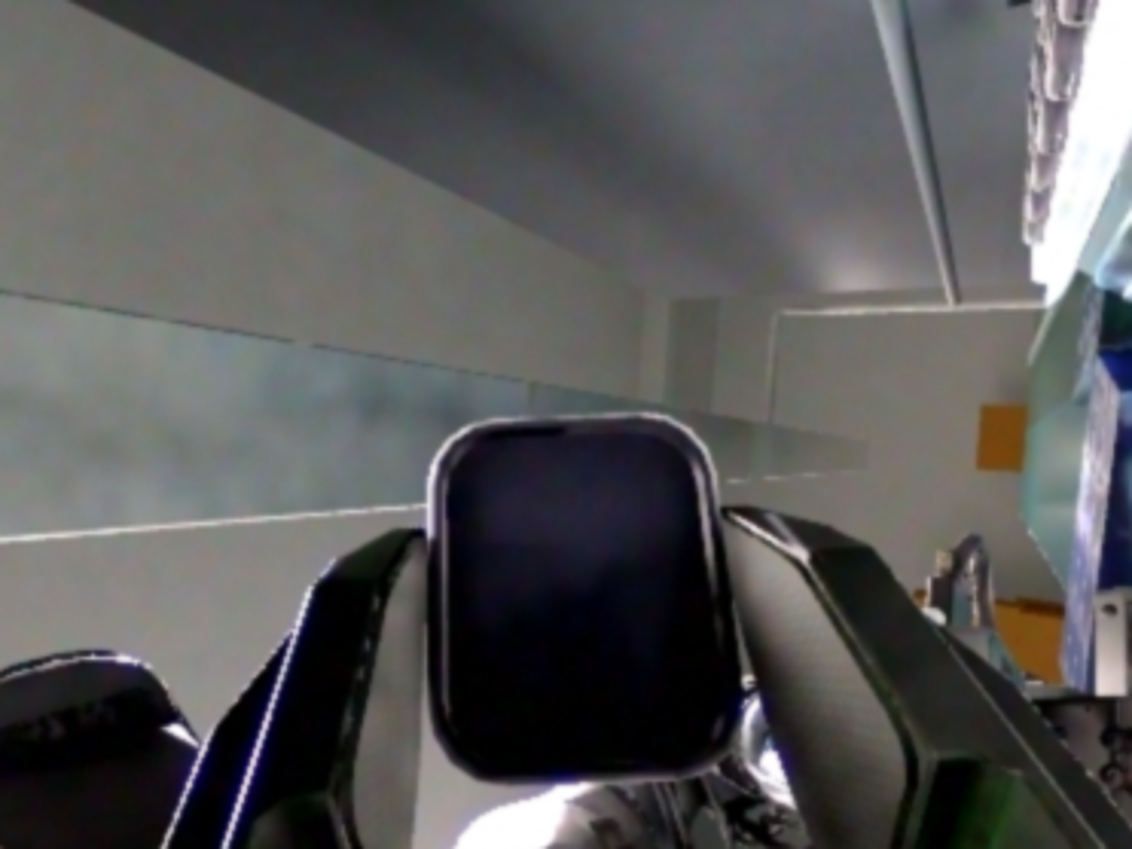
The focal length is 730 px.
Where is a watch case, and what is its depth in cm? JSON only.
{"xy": [599, 548], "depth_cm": 10.2}
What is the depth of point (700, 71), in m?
1.014
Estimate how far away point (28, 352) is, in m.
0.524
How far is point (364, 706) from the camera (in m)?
0.062
